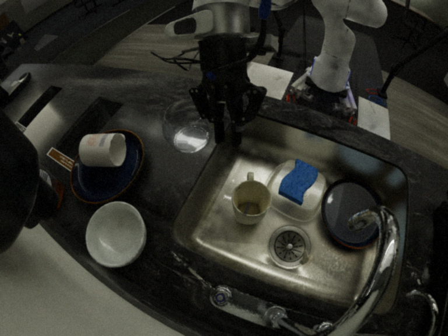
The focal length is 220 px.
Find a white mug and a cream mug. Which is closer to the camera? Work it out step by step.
White mug: pixel (91, 146), depth ~ 44.7 cm
Cream mug: pixel (248, 190), depth ~ 56.0 cm
Comparison: 44.7 < 56.0
Closer to the camera: white mug
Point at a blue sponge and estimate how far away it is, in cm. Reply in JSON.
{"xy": [294, 185], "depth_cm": 54.7}
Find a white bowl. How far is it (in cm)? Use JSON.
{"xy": [112, 233], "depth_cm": 42.0}
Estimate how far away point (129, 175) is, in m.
0.493
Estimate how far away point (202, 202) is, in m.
0.585
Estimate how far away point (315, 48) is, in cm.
102.6
